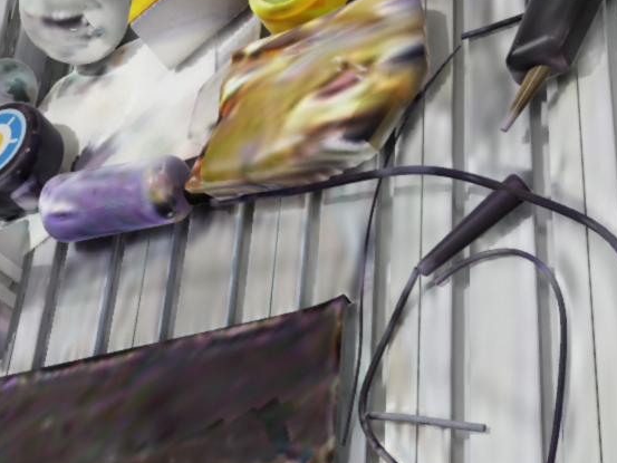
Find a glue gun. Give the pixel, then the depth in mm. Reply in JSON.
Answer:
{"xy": [576, 0], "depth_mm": 659}

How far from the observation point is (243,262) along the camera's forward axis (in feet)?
2.400

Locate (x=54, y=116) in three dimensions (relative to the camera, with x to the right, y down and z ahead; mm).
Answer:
(-170, -77, 874)

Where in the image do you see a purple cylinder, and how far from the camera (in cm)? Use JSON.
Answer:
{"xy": [155, 183], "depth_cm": 73.5}

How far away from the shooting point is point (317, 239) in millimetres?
713

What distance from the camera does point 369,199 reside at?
69.6 cm

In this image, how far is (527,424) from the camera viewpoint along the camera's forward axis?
57.7 cm

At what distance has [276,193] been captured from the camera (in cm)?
71.5

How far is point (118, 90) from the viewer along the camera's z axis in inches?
33.61

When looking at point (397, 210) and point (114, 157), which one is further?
point (114, 157)

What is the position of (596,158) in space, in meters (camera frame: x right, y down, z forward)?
(0.143, -0.036, 0.635)

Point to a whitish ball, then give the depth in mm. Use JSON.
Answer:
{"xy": [61, 3], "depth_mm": 834}

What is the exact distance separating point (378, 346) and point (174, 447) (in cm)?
12.2

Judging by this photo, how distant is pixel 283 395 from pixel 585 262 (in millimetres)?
165

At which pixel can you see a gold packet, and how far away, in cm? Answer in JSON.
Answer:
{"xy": [260, 129], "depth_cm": 70.6}

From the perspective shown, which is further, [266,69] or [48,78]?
[48,78]

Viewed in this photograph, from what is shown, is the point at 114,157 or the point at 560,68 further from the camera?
the point at 114,157

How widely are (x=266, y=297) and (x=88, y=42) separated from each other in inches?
9.87

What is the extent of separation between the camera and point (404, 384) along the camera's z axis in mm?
622

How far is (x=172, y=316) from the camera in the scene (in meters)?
0.737

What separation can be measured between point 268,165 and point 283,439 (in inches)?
5.96
